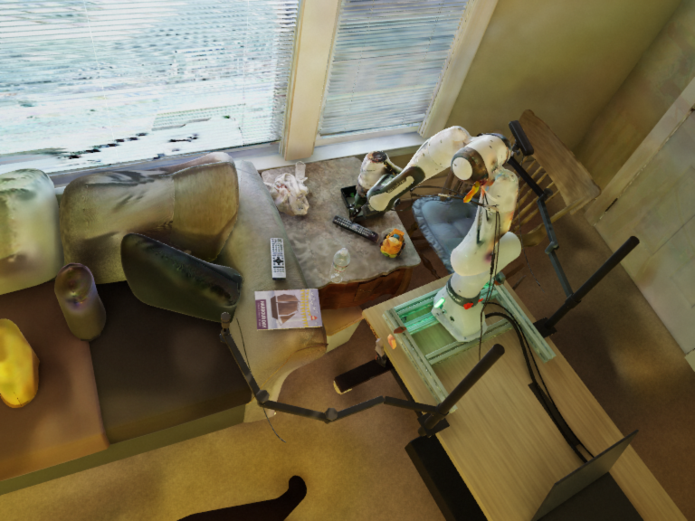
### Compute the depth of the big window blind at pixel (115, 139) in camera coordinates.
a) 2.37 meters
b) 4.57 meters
a

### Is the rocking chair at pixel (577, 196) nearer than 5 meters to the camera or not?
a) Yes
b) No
a

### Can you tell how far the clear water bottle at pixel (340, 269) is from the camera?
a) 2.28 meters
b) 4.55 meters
a

